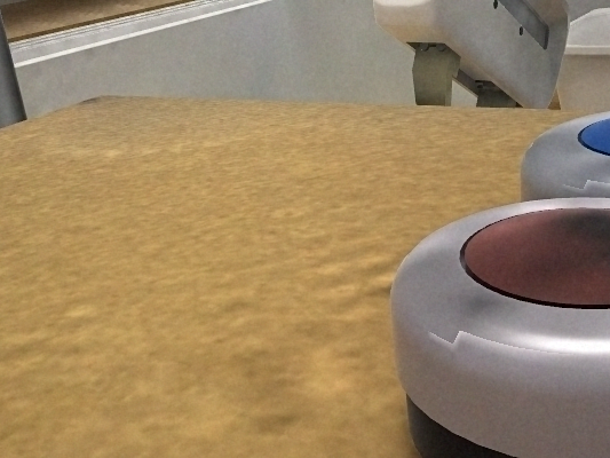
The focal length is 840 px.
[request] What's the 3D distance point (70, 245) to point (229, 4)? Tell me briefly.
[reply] Around 459 mm, point to point.
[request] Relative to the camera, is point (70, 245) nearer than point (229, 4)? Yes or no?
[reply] yes
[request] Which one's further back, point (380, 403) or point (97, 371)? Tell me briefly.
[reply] I'd go with point (97, 371).
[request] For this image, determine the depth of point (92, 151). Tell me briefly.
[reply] Approximately 413 mm.
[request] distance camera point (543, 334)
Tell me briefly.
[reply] 131 mm or so.
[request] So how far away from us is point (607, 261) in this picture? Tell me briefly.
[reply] Somewhere near 145 mm.
